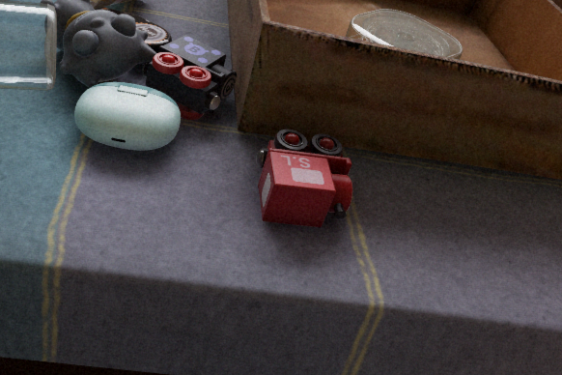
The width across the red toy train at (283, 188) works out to 4.7 centimeters.
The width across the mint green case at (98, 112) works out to 5.8 centimeters.
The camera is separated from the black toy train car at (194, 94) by 36.1 centimeters.
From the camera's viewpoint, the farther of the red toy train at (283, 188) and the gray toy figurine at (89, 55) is the gray toy figurine.
